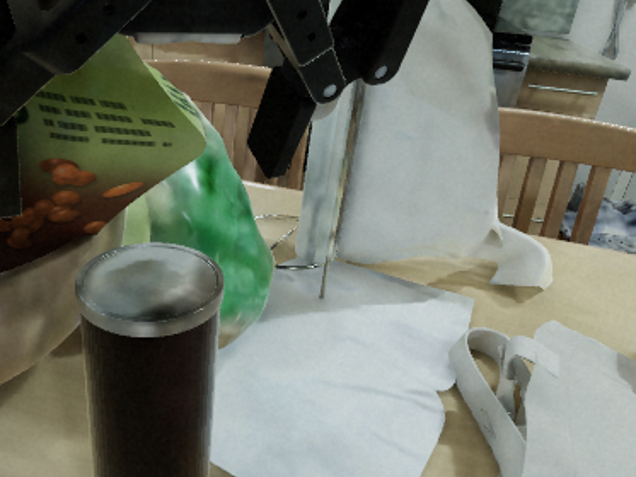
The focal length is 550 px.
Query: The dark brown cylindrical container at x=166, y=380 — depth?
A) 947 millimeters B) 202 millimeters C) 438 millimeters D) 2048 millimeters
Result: B)
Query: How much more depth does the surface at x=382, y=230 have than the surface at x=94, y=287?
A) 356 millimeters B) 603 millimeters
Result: A)
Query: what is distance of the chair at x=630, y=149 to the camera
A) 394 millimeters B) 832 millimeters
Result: B)
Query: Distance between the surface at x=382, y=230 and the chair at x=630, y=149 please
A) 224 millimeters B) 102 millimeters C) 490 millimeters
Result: C)
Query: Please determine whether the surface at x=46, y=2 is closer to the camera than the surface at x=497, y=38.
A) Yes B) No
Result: A)
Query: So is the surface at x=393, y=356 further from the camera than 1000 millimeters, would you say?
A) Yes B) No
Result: B)
